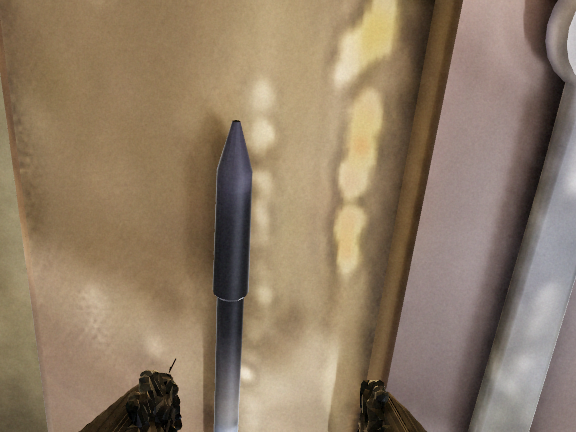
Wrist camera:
Taking depth into account, the point at x=559, y=79 and the dark pen seen at x=230, y=284 are 0.092 meters apart.
Comparing how far the dark pen seen at x=230, y=284 and the point at x=526, y=67 are from the camera, the farther is the dark pen seen at x=230, y=284.
The distance from the camera to the silver combination wrench seen at x=552, y=283 is 0.142 meters.
By my estimate, the point at x=513, y=141 is 0.134 meters from the camera.
Looking through the camera, the point at x=571, y=241 is about 0.137 meters away.
In camera coordinates, the point at x=456, y=317 has a depth of 0.152 meters.
